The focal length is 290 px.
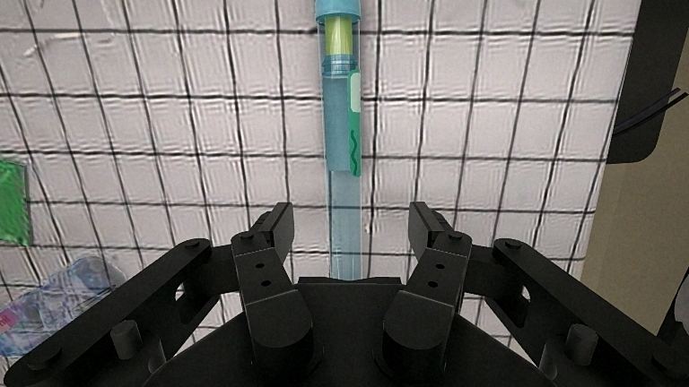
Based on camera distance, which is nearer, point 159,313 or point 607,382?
point 607,382

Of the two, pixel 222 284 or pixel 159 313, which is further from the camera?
pixel 222 284

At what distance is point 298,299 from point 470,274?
6.8cm

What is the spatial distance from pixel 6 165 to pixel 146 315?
1.030ft

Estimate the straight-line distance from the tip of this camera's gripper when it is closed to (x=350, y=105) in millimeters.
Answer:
95

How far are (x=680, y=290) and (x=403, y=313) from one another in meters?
0.381

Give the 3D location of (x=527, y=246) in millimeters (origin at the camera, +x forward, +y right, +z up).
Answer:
(100, 64, -19)

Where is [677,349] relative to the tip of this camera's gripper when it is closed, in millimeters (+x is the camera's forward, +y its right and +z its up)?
(138, 336, -145)

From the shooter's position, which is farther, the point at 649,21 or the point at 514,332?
the point at 649,21

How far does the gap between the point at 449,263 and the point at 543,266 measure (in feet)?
0.106

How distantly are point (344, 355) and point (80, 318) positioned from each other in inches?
2.58

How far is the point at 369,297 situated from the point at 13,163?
357 mm

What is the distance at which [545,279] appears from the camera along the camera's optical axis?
82mm

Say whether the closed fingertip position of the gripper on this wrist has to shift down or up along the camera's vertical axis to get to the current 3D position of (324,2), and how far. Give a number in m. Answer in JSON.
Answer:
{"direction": "up", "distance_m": 0.139}

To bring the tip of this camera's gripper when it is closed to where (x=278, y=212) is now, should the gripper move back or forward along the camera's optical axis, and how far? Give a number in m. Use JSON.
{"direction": "back", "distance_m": 0.018}

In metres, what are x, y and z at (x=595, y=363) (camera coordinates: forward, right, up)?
(0.064, 0.056, -0.038)

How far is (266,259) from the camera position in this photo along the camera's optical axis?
0.085 metres

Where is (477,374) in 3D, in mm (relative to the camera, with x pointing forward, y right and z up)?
(56, 26, -35)

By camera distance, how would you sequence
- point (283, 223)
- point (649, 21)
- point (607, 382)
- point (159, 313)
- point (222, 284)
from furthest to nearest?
point (649, 21)
point (283, 223)
point (222, 284)
point (159, 313)
point (607, 382)

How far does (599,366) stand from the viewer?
63 mm

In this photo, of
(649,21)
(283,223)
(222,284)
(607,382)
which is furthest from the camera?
(649,21)

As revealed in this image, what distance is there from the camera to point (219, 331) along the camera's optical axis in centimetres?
6.7

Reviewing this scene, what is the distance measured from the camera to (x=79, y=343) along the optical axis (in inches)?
2.47

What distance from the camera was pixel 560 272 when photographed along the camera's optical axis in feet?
0.279

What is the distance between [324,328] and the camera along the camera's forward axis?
6.7 centimetres

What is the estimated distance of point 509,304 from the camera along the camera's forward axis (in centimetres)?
10.0

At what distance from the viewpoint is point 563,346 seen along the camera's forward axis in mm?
69
